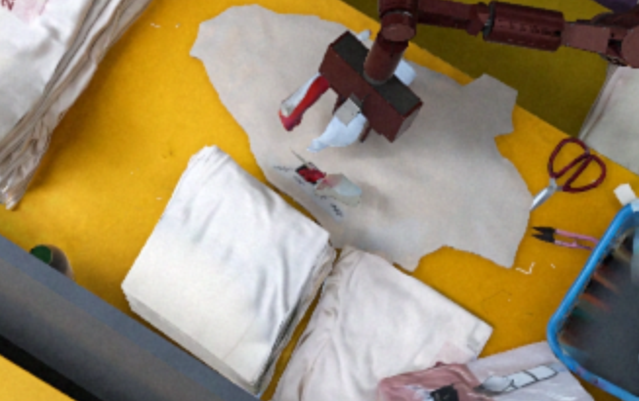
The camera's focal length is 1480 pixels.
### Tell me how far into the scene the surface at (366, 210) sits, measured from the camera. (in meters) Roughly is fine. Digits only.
2.4

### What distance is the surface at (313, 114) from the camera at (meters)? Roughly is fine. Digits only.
2.4

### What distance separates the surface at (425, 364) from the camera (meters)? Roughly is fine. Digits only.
2.3

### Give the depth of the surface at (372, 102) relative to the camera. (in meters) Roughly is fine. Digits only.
2.2

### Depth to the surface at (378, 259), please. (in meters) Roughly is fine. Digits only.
2.4

